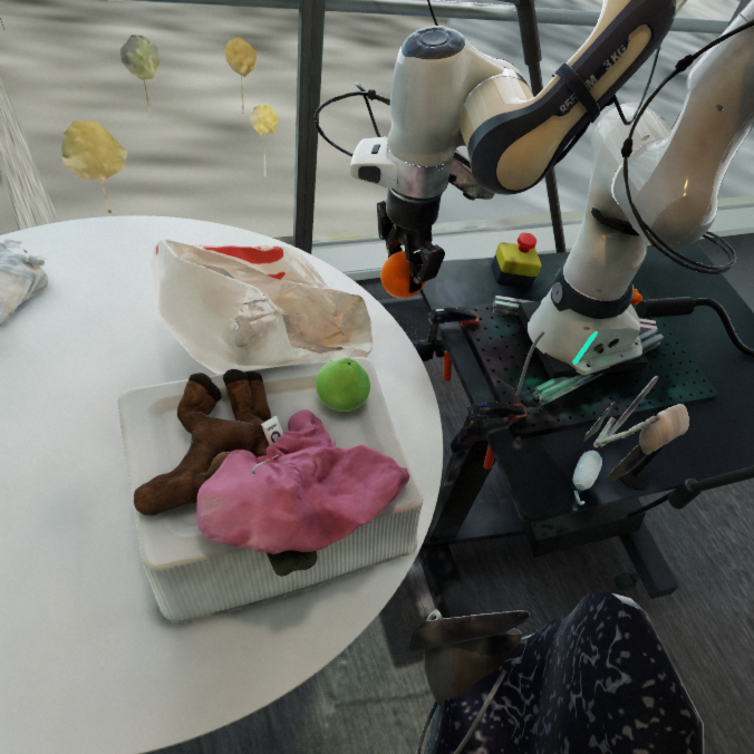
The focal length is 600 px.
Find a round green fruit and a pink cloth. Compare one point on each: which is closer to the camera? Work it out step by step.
Round green fruit: pixel (344, 382), depth ≈ 82.9 cm
Pink cloth: pixel (278, 498), depth ≈ 69.3 cm
Comparison: 69.3 < 82.9
Closer to the camera: pink cloth
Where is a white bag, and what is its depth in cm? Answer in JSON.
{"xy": [233, 318], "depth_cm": 76.3}
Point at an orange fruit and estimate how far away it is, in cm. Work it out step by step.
Position in the image: (394, 282)
Edge pixels: (388, 257), (406, 297)
Span in the image = √((406 - 388)² + (297 - 257)²) = 44 px
Actual span ≈ 6.7 cm
Depth = focal length · actual span / span in the image = 600 · 6.7 / 44 = 91.4 cm
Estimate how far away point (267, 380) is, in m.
0.875
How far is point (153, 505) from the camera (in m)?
0.707
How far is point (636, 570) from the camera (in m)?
1.820
